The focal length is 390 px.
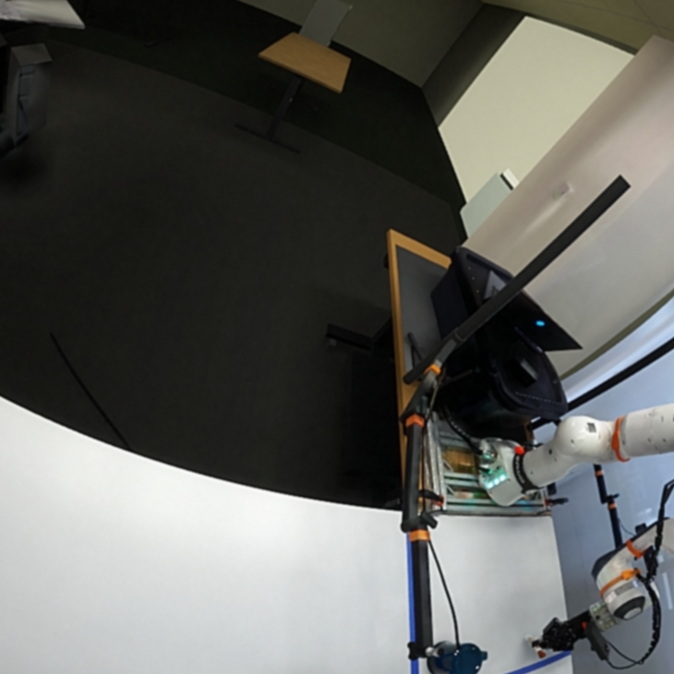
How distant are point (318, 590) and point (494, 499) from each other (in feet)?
1.86

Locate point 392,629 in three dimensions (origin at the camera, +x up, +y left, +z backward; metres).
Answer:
(-0.679, -0.105, -0.719)

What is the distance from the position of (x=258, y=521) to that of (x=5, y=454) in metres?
0.56

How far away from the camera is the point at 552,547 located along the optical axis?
103.7 cm

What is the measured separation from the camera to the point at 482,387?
3.631ft

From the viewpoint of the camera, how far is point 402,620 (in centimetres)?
73.9

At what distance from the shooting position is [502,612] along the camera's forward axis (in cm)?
83.3

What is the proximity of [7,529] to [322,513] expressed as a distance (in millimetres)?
691

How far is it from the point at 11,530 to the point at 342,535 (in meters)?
0.72

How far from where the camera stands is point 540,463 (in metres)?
0.87

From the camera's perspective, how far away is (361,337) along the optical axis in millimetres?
2099

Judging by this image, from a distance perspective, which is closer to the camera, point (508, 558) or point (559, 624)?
point (559, 624)

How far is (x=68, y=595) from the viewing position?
495 mm

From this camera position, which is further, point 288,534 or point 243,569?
point 288,534

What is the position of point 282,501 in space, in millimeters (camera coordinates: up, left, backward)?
(-368, 127, -814)

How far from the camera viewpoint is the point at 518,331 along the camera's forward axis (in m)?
1.26

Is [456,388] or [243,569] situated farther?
[456,388]
